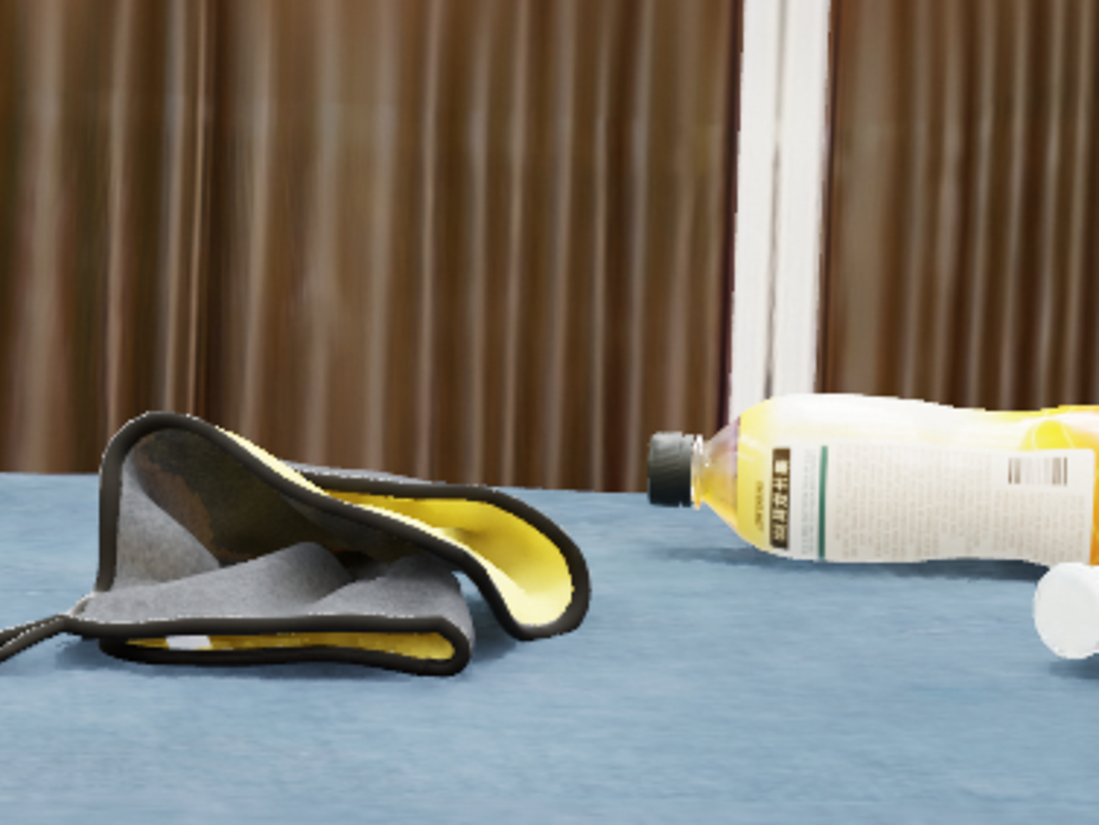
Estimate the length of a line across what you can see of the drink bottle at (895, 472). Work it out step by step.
True span ≈ 6.3 cm
Endpoints: (893, 562), (897, 399)
Apparent span = √((897 - 893)² + (562 - 399)²) = 163 px
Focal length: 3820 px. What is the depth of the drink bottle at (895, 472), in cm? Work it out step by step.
Distance from the camera = focal length · true span / apparent span = 3820 · 6.3 / 163 = 147.6 cm
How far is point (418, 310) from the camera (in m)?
2.06
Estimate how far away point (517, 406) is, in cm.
207.5
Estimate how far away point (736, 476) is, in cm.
149.6
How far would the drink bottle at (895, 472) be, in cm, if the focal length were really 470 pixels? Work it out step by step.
Distance from the camera = focal length · true span / apparent span = 470 · 6.3 / 163 = 18.2 cm
